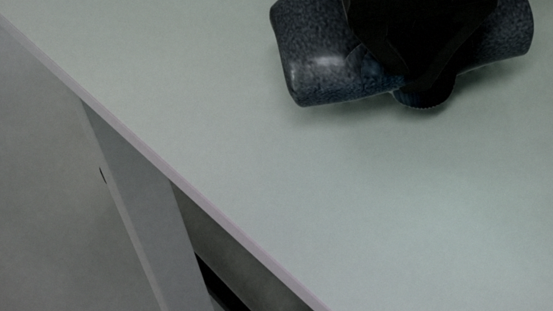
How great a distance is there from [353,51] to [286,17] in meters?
0.05

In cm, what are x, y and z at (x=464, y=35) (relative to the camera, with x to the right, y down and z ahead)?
(8.7, -5.6, 41.5)

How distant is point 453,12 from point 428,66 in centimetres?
5.1

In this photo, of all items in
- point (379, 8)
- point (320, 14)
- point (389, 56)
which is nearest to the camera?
point (379, 8)

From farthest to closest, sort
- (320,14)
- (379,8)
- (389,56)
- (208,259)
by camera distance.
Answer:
1. (208,259)
2. (320,14)
3. (389,56)
4. (379,8)

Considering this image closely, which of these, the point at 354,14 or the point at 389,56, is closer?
the point at 354,14

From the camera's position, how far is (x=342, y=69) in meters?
0.44

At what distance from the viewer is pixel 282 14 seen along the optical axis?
18.28 inches

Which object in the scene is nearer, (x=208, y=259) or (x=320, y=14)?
(x=320, y=14)

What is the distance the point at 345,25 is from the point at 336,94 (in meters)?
0.04

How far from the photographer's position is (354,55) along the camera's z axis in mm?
434

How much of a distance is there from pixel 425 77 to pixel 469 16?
5.5 cm

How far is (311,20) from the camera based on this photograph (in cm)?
45.4

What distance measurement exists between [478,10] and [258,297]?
0.76 meters

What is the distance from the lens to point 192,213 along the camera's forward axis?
3.914 ft

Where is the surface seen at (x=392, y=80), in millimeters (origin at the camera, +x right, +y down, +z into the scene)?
(57, -37, 442)

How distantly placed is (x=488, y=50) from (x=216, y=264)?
770 millimetres

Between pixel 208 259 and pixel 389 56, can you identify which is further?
pixel 208 259

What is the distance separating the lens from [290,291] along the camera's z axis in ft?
3.59

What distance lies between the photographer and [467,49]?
437mm

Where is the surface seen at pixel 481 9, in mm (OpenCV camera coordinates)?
(90, -64, 392)

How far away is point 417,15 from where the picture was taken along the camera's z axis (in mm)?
389

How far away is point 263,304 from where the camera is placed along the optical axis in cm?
110.4
